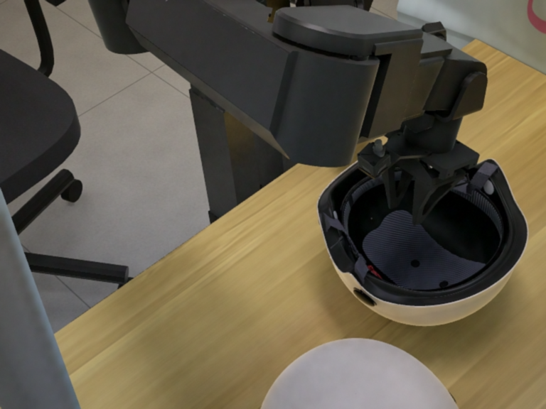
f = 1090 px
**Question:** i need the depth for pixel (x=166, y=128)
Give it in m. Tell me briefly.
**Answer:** 2.76 metres or so.

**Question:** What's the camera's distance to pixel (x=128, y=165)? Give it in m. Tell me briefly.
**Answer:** Pixel (x=128, y=165) sits about 2.68 metres away.

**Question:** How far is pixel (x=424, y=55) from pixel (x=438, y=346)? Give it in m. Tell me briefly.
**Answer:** ~0.43 metres

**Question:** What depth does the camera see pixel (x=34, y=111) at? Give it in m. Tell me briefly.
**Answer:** Its depth is about 2.09 metres.

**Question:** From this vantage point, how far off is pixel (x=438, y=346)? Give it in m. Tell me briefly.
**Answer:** Depth: 1.31 metres.

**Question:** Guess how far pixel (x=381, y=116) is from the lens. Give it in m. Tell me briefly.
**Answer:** It's about 0.93 metres away.

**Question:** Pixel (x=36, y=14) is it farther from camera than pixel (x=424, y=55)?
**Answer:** Yes

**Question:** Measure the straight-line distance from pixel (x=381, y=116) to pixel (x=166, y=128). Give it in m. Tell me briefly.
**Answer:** It comes to 1.87 metres.

